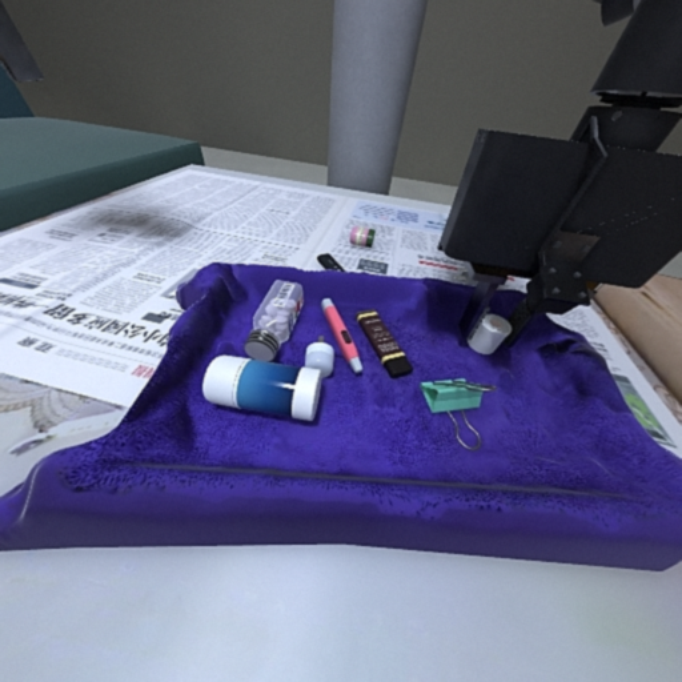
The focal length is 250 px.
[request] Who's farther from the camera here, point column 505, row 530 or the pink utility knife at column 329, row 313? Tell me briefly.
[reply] That's the pink utility knife at column 329, row 313.
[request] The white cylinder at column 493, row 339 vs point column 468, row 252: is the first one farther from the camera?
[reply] yes
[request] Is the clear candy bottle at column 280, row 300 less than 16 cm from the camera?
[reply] no
